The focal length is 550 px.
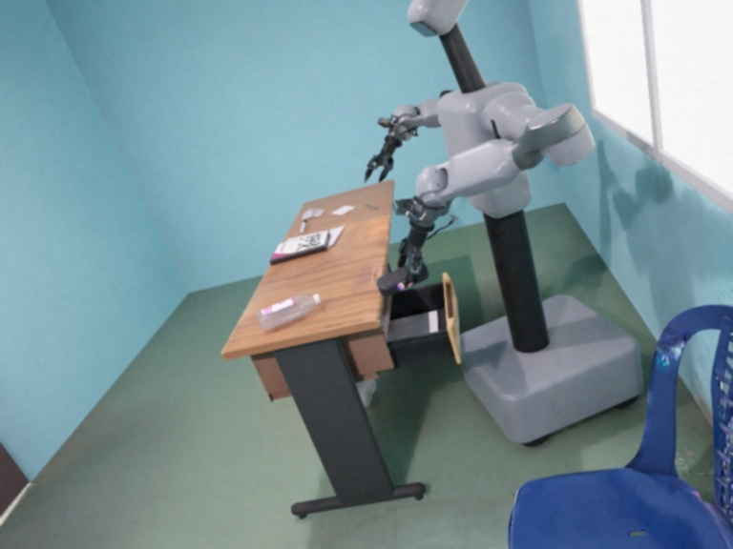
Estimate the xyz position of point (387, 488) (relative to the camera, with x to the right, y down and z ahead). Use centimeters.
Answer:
(6.8, 71.0, 183.0)

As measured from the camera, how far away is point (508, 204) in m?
1.690

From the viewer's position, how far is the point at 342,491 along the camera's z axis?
1.851 m

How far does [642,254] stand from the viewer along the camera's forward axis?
6.905 ft

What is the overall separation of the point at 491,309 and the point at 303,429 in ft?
3.634

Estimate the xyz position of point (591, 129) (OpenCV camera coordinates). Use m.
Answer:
(0.987, -0.639, 2.427)

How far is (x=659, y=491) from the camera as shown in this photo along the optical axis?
1.158m

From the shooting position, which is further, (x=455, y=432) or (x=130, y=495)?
(x=130, y=495)

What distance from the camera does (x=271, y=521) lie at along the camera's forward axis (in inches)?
77.19

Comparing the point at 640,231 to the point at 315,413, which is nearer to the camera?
the point at 315,413

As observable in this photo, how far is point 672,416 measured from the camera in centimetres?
112.8

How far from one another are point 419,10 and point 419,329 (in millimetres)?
981

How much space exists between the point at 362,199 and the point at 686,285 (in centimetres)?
141.3

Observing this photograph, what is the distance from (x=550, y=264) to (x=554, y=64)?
3.452 ft

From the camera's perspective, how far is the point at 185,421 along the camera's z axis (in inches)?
106.70

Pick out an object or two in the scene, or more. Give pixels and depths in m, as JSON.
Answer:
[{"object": "open desk drawer", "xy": [431, 299], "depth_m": 1.969}, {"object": "clear plastic bottle", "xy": [293, 311], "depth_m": 1.640}, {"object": "black glasses case", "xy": [392, 281], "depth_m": 1.551}]

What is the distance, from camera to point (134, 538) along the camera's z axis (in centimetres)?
209.5

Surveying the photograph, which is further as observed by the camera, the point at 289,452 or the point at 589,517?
the point at 289,452
